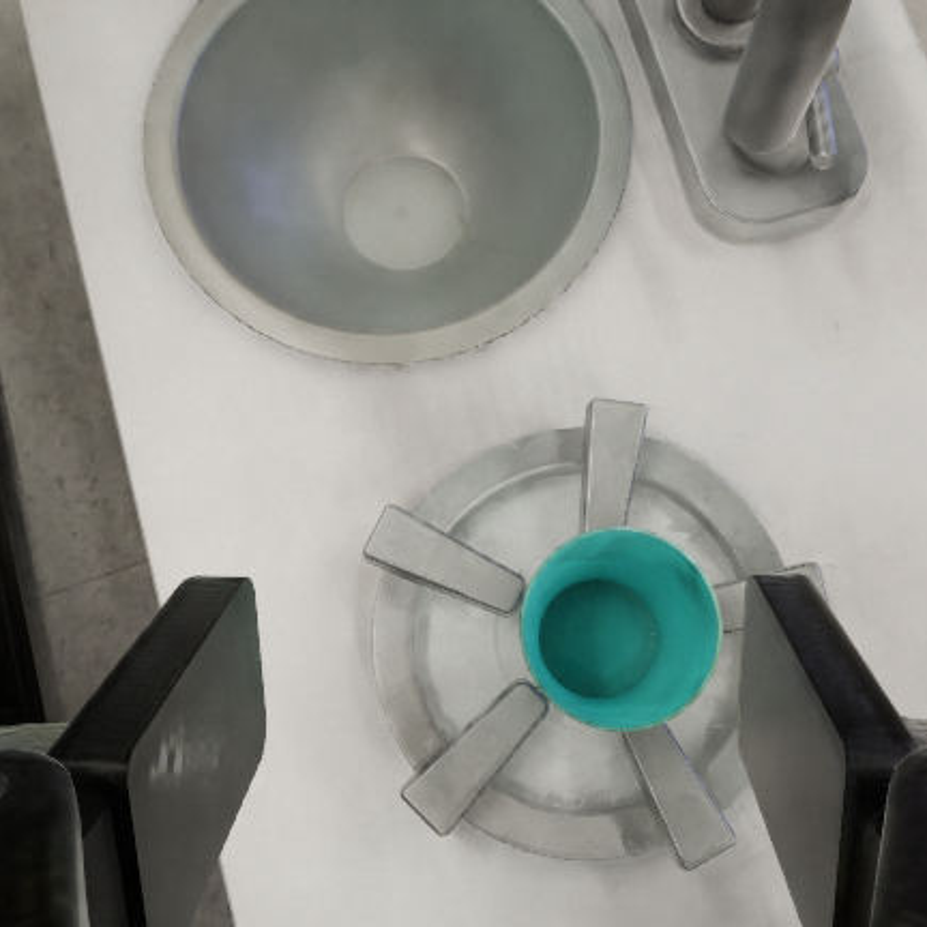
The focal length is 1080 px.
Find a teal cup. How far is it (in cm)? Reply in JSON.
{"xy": [638, 597], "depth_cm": 32.6}
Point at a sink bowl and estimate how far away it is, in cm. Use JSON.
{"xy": [325, 234], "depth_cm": 42.4}
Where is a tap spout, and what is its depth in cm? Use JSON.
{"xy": [775, 76], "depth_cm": 24.6}
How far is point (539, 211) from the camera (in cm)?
41.1
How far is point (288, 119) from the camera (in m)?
0.417
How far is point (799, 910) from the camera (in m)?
0.096
